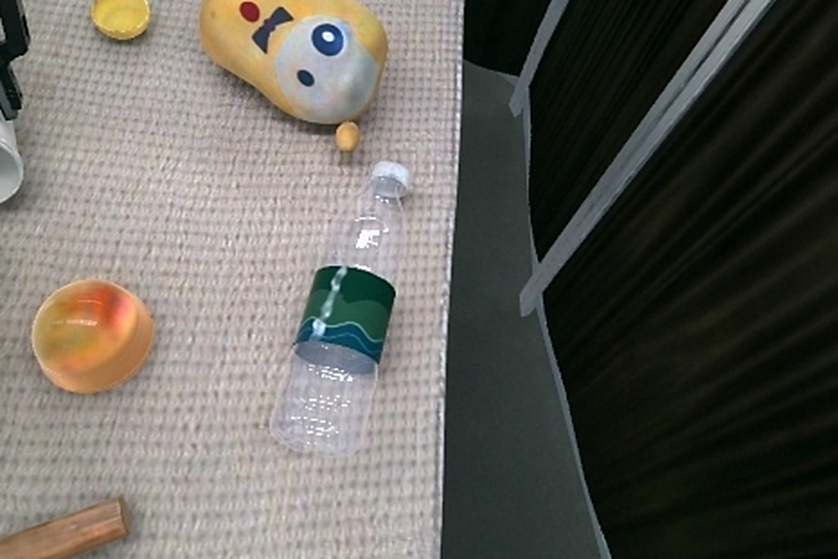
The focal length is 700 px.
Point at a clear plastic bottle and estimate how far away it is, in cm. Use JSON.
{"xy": [349, 311], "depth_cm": 46.4}
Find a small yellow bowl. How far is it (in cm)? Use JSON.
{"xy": [112, 18], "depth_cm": 62.1}
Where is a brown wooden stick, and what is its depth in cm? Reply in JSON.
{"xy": [49, 543], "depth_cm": 40.9}
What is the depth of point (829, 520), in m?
0.601
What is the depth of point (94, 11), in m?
0.606
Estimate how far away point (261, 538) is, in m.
0.452
